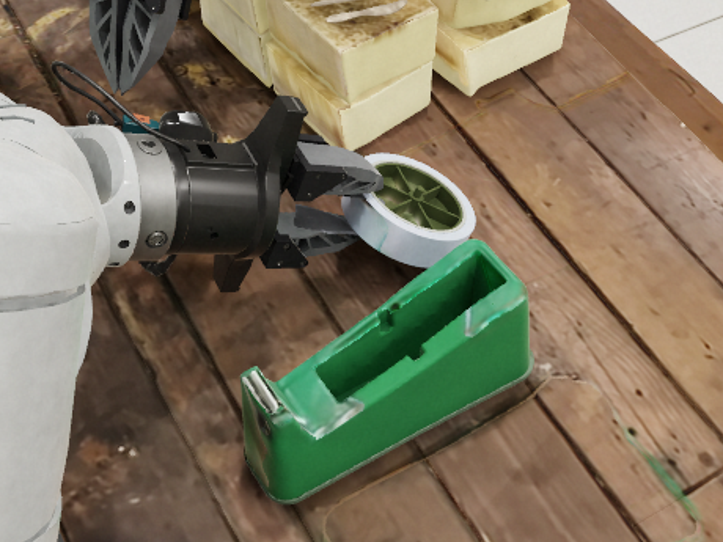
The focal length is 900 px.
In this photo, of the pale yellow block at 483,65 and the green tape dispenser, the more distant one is the pale yellow block.
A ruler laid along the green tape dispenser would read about 207 millimeters.
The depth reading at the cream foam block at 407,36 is 715 millimeters.
